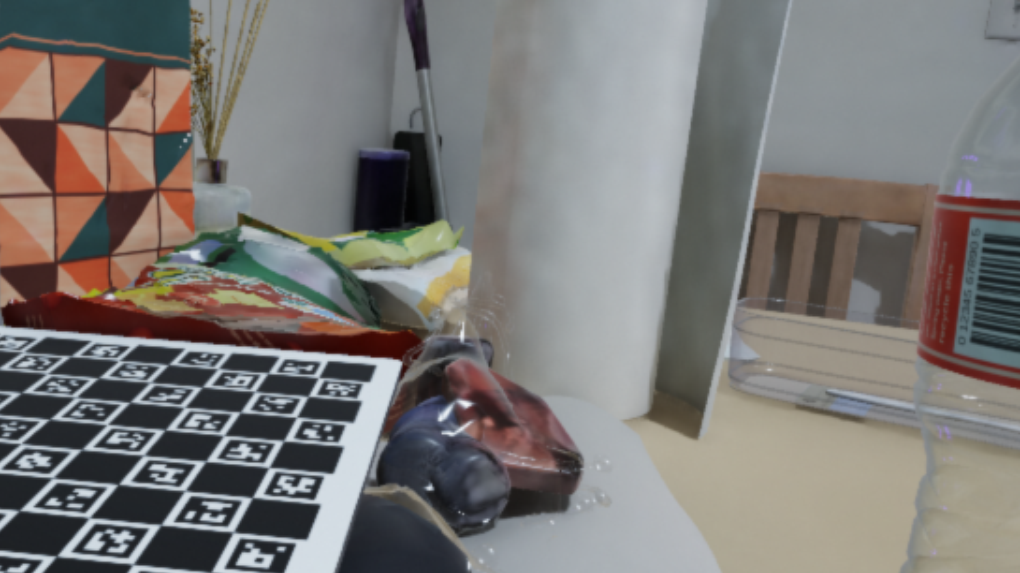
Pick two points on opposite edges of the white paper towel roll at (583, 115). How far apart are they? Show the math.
True span ≈ 14.7 cm
Endpoints: (486, 97), (763, 149)
Span in pixels = √((763 − 486)² + (149 − 97)²) = 282 px
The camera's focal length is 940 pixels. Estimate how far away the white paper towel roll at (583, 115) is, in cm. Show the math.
Distance from the camera = focal length × true span ÷ span in pixels = 940 × 14.7 ÷ 282 = 49.0 cm
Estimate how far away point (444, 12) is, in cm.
160.4
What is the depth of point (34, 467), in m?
0.285
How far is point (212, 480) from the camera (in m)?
0.282
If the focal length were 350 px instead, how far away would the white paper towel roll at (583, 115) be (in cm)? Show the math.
Distance from the camera = focal length × true span ÷ span in pixels = 350 × 14.7 ÷ 282 = 18.2 cm
